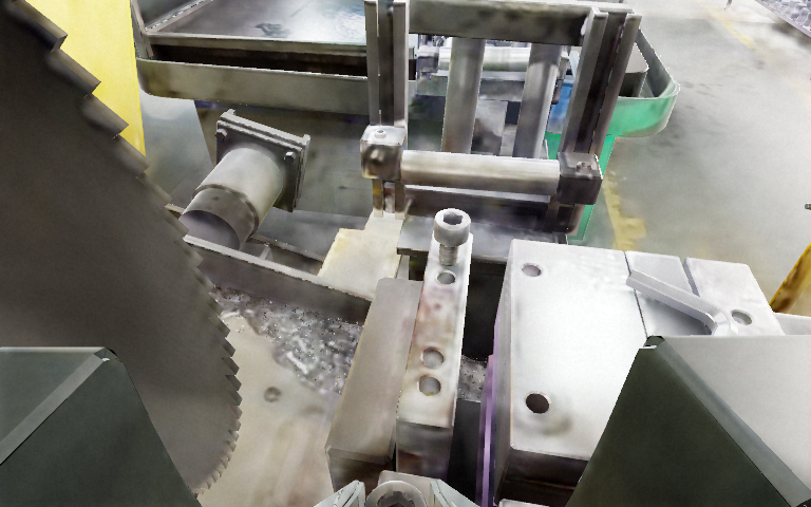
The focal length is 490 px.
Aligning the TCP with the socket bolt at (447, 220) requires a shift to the right.
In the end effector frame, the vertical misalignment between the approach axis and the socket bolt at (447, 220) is one inch up.
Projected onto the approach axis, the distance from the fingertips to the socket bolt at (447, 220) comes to five inches.
